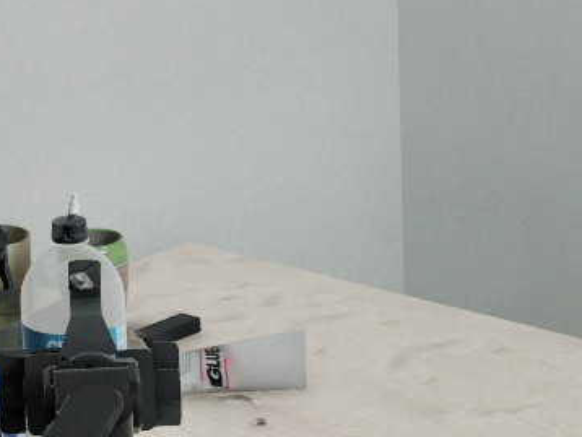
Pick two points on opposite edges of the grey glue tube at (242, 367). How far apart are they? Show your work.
True span ≈ 4.8 cm
Edges: (241, 339), (244, 391)
Span in pixels = √((244 - 241)² + (391 - 339)²) = 52 px
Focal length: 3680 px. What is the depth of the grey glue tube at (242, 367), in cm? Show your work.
Depth = focal length · true span / span in pixels = 3680 · 4.8 / 52 = 339.7 cm
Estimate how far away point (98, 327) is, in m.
2.924
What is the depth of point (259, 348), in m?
3.257
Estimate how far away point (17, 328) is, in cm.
339.3
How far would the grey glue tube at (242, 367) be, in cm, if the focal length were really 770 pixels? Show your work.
Depth = focal length · true span / span in pixels = 770 · 4.8 / 52 = 71.1 cm
